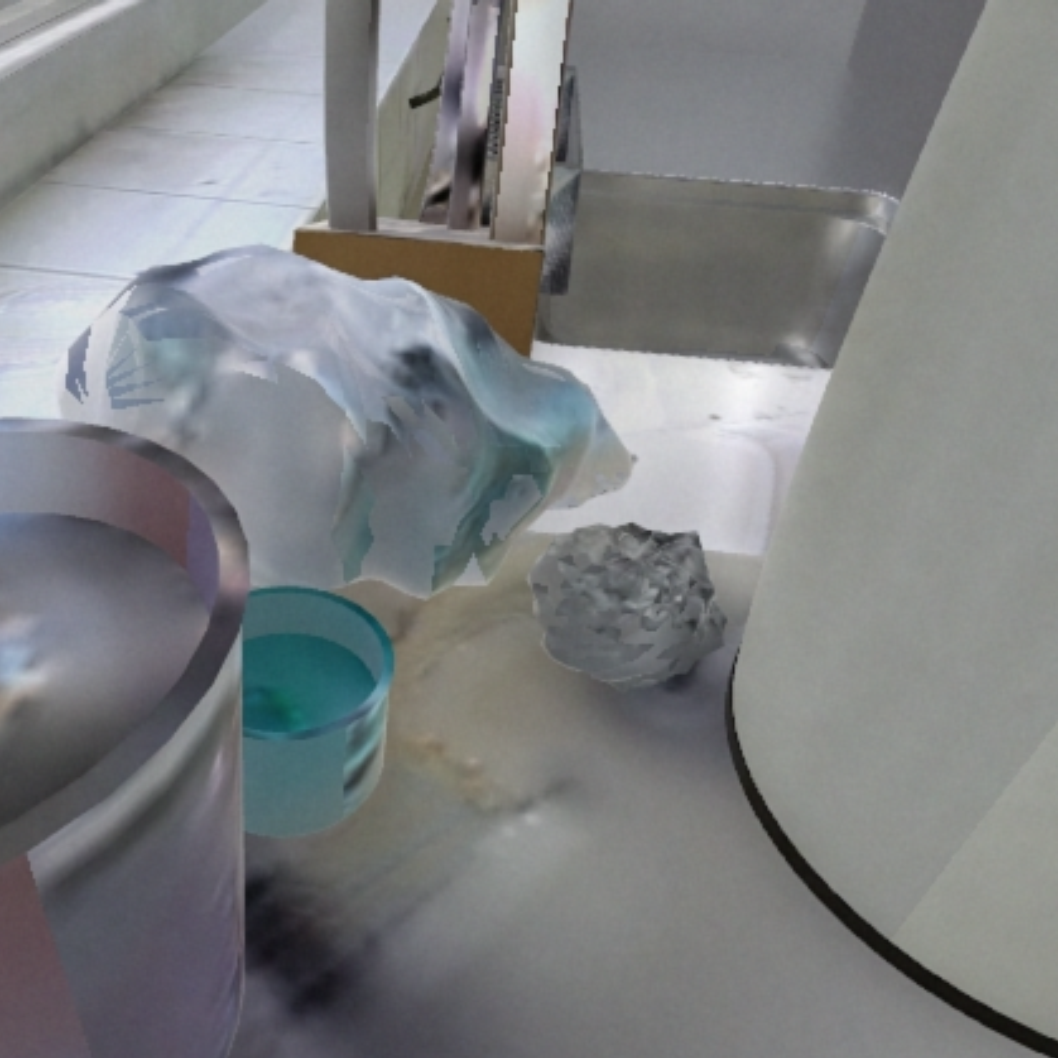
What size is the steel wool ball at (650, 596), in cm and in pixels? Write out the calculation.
True span ≈ 4.2 cm
Edge pixels: (540, 627), (711, 580)
Span in the image = √((711 − 540)² + (627 − 580)²) = 177 px
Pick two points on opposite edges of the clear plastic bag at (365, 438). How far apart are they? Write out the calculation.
True span ≈ 10.0 cm
Edge pixels: (161, 265), (506, 557)
Span in the image = √((506 − 161)² + (557 − 265)²) = 452 px
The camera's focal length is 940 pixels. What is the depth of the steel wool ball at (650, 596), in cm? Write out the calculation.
Distance from the camera = focal length × true span / span in the image = 940 × 4.2 / 177 = 22.3 cm
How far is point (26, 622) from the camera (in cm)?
10.8
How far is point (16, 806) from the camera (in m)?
0.09
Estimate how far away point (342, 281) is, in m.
0.19
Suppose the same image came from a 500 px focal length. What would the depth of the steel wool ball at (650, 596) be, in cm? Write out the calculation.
Distance from the camera = focal length × true span / span in the image = 500 × 4.2 / 177 = 11.9 cm
